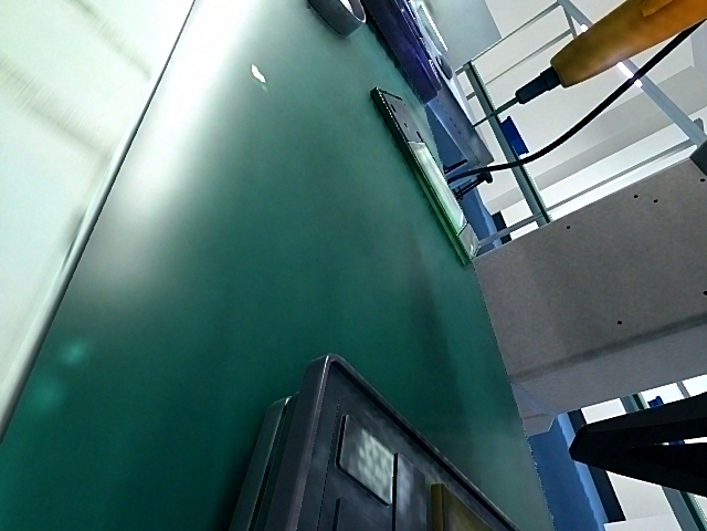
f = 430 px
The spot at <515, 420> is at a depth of 290mm.
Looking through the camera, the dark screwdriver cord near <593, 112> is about 350mm away.
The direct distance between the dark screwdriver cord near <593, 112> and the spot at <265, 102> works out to 289mm.
